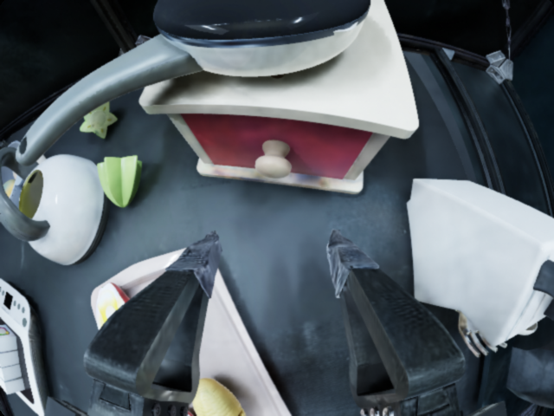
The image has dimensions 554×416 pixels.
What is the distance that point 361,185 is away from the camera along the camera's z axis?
19.5cm

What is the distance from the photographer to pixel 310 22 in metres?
0.068

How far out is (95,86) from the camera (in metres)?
0.069

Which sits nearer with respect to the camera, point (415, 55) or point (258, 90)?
point (258, 90)

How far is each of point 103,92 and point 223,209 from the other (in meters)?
0.143

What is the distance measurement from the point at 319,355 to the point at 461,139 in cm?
28.4

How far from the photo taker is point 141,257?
194mm

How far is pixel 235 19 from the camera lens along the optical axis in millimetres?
66

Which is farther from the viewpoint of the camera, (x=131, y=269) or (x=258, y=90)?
(x=131, y=269)

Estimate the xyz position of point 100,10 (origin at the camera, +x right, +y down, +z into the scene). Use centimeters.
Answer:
(-19.7, -22.0, 14.4)

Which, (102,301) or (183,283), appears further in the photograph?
(102,301)

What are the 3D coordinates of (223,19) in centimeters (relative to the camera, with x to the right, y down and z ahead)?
(-2.0, -7.0, 6.6)

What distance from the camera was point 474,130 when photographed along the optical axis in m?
0.206

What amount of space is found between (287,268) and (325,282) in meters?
0.033

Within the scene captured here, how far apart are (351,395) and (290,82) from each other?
9.60 inches

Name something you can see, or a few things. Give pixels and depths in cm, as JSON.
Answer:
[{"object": "frying pan", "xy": [147, 68], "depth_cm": 7.7}, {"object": "green toy", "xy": [127, 176], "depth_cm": 18.7}]

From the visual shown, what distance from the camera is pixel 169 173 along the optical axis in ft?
0.701

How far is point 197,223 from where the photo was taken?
0.201 m
